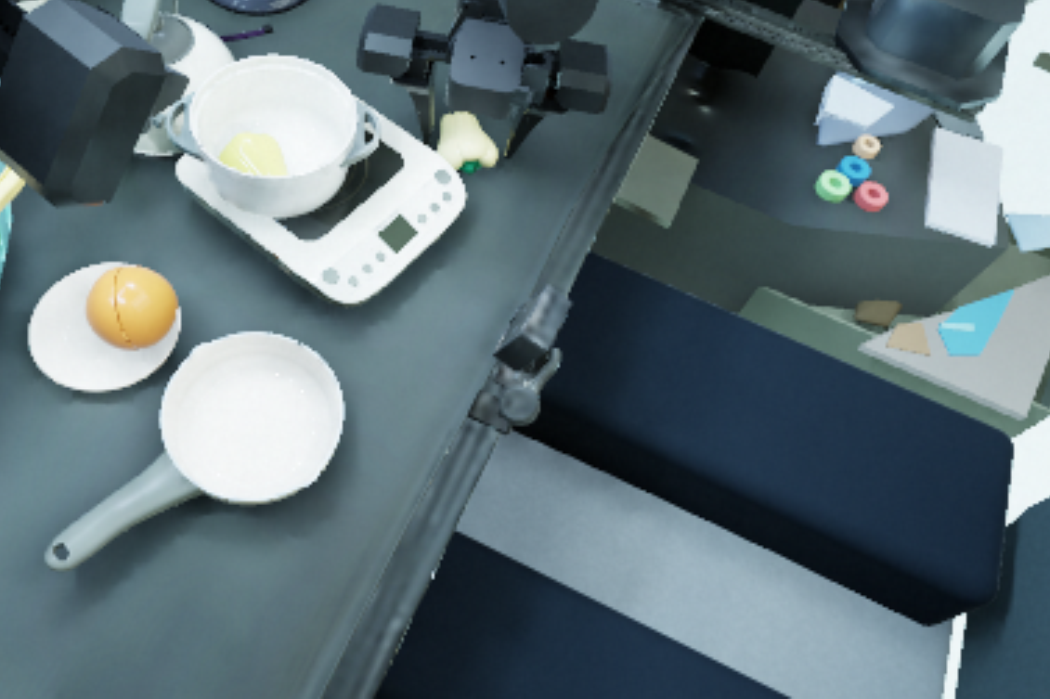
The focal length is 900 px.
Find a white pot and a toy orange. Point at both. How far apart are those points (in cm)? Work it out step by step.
White pot: at (218, 112), depth ~ 66.9 cm
Toy orange: at (140, 304), depth ~ 58.2 cm
Difference across the image ~ 14.5 cm
Depth difference = 66.9 - 58.2 = 8.7 cm
Straight-line distance = sqrt(difference across the image**2 + depth difference**2) = sqrt(14.5**2 + 8.7**2) = 16.9 cm
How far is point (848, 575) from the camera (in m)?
0.796
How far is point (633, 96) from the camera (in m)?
0.807
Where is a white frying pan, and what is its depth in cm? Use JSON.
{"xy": [221, 433], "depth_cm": 59.9}
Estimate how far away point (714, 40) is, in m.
1.147
